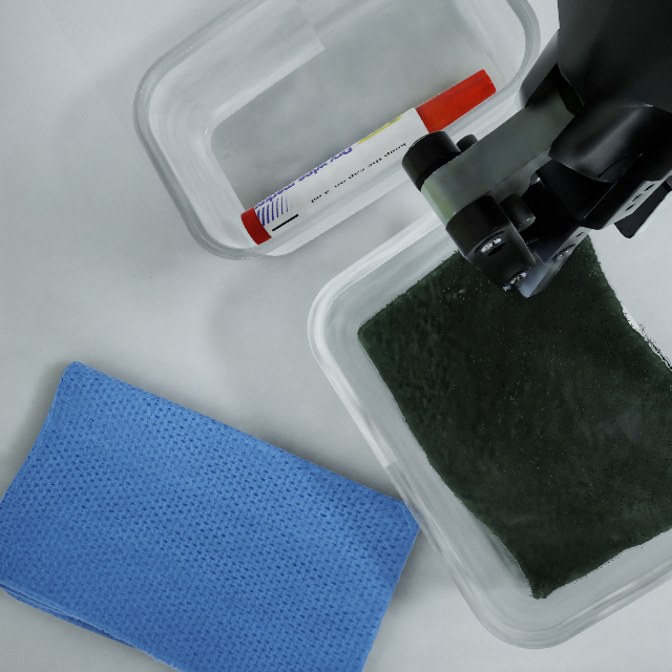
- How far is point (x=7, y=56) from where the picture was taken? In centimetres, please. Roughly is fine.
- 49 centimeters from the camera.
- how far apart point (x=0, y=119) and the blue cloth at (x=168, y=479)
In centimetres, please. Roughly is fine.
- 23 centimeters
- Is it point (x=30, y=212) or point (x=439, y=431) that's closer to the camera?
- Point (x=439, y=431) is the nearer one.
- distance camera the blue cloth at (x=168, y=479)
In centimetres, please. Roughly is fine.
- Roughly 42 centimeters from the viewpoint.
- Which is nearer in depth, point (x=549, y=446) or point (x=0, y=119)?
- point (x=549, y=446)
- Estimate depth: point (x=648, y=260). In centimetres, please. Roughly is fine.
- About 40 centimeters.
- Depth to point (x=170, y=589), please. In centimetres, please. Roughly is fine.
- Depth: 41 centimeters.
